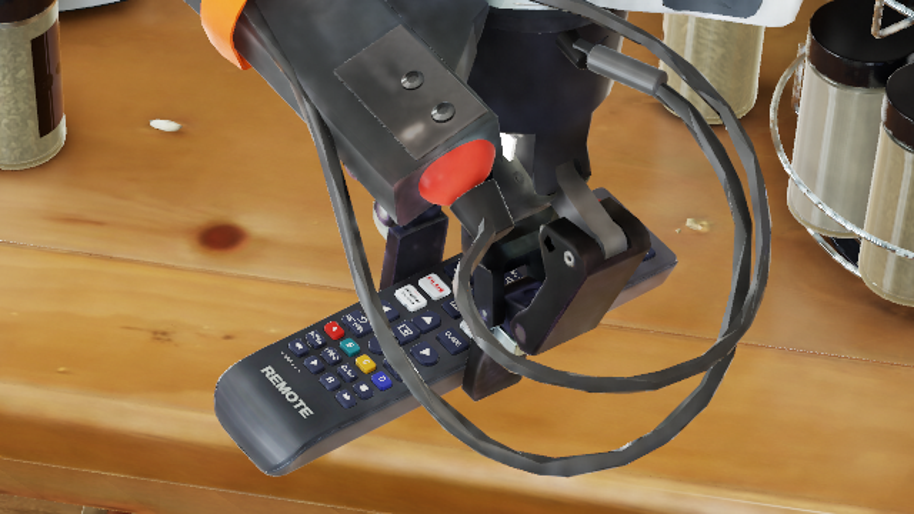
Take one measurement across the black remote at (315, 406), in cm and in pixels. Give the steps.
Actual span ≈ 4.3 cm
Edges: (281, 338), (337, 448)
Apparent span = √((337 − 281)² + (448 − 338)²) = 123 px
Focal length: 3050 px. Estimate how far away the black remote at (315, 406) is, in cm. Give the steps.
Depth = focal length × actual span / apparent span = 3050 × 4.3 / 123 = 106.6 cm
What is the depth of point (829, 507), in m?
1.143
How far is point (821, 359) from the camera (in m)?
1.203
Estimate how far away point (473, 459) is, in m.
1.156
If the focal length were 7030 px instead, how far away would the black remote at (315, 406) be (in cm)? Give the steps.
Depth = focal length × actual span / apparent span = 7030 × 4.3 / 123 = 245.8 cm
